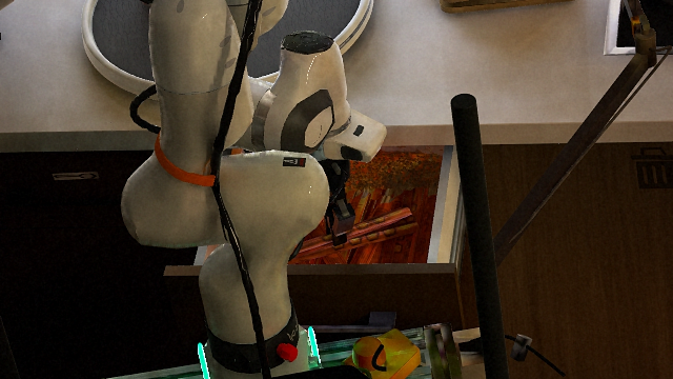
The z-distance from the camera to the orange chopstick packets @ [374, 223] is 320 centimeters.
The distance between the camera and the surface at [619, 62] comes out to 326 centimeters.
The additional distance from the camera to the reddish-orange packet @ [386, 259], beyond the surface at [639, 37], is 45 centimeters.
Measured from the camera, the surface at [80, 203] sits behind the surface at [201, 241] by 63 centimeters.
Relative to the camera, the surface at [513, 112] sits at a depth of 321 centimeters.
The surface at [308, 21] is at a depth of 340 centimeters.
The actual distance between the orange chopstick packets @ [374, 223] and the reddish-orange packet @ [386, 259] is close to 6 centimeters.
